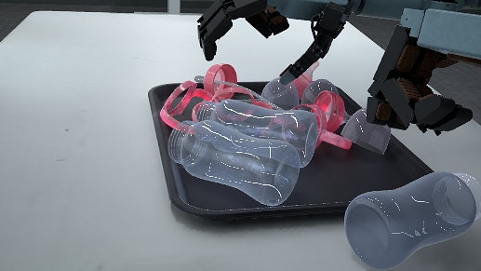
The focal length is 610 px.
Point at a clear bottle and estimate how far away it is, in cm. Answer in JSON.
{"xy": [268, 165], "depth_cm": 60.7}
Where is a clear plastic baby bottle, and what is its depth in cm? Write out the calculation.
Pixel: (400, 229)
Opposite edges: (401, 187), (429, 244)
Apparent size = sqrt((429 - 401)^2 + (244 - 187)^2) = 64 px
Real size: about 5.7 cm
Distance from the camera = focal length * real size / apparent size = 610 * 5.7 / 64 = 54.3 cm
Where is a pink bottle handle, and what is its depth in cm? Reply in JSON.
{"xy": [232, 90], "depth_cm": 82.1}
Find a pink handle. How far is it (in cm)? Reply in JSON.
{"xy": [198, 92], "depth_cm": 89.1}
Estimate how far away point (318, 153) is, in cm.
77.7
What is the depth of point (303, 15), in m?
0.780
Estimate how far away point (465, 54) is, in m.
0.445
